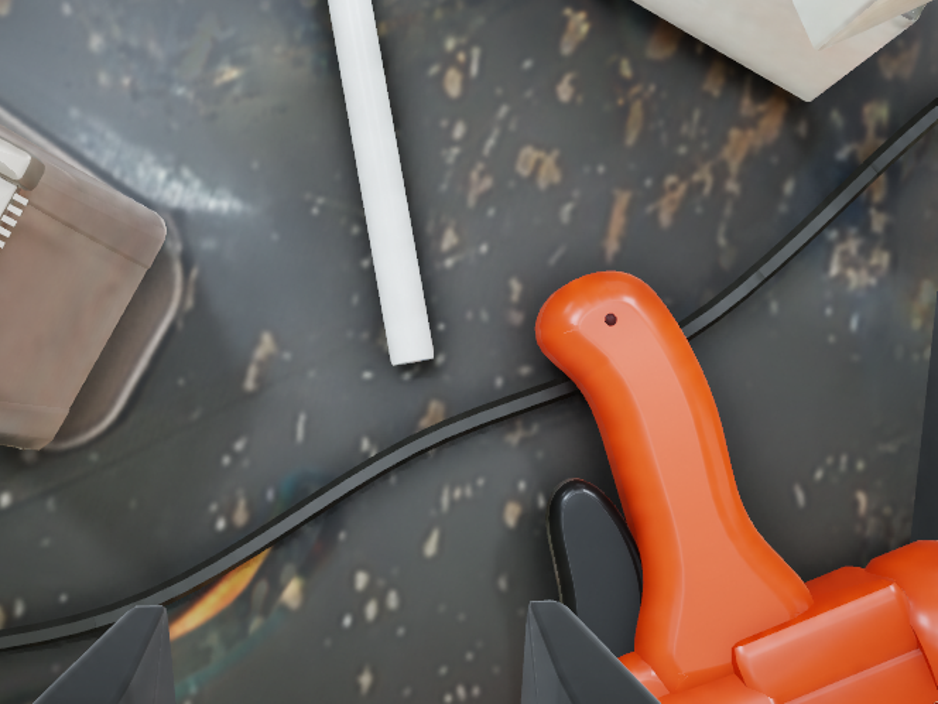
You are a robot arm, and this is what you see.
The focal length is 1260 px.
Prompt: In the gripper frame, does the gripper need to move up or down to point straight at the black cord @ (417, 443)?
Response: Move the gripper down.

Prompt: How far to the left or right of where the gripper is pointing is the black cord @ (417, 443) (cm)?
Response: 1.3 cm to the right, more or less.

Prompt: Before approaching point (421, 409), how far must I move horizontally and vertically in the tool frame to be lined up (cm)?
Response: Move the gripper 1.5 cm to the right and 8.0 cm down.

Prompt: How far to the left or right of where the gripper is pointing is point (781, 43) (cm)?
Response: 9.7 cm to the right, more or less.

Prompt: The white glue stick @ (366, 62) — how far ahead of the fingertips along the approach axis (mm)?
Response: 207 mm along the approach axis.

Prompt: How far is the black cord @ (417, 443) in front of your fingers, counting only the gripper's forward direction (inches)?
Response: 6.4 in along the approach axis.

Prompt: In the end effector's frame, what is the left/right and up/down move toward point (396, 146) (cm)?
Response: To line the gripper up with point (396, 146) in its own frame, it should move 0.9 cm to the right and 2.3 cm down.

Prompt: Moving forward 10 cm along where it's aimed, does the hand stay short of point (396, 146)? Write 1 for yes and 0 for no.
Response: 1

